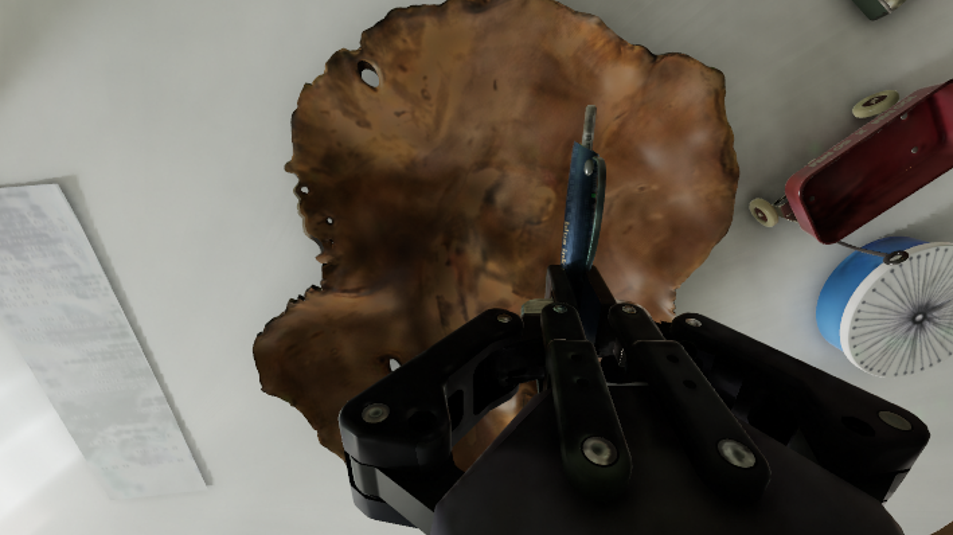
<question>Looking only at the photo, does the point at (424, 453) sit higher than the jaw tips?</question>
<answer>No.</answer>
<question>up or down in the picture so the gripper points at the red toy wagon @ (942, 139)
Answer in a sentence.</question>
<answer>The gripper, to aim squarely at the red toy wagon, must move in the image up.</answer>
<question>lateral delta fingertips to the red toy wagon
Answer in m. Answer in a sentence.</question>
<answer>The horizontal offset in the image from the tool tip to the red toy wagon is 0.237 m right.</answer>
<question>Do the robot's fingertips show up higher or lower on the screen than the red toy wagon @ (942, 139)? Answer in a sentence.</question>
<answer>In the image, the robot's fingertips appear lower than the red toy wagon @ (942, 139).</answer>
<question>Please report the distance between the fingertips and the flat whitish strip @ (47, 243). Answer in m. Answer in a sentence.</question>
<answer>Measured from the fingertips, the flat whitish strip @ (47, 243) is 0.322 m away.</answer>
